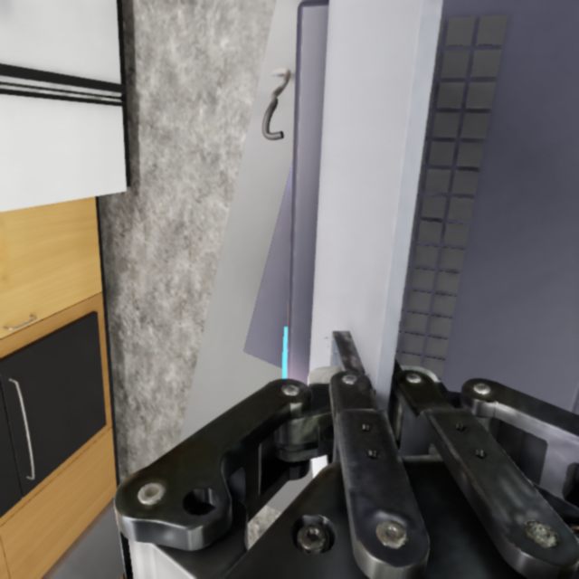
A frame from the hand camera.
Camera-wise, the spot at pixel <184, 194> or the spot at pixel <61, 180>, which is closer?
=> The spot at pixel <61, 180>.
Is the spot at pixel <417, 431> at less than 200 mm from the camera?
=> Yes.
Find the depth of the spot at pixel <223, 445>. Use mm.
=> 95 mm.
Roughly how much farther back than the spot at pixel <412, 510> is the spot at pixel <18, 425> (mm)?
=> 1412 mm.
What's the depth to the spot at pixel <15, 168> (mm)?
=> 1145 mm.
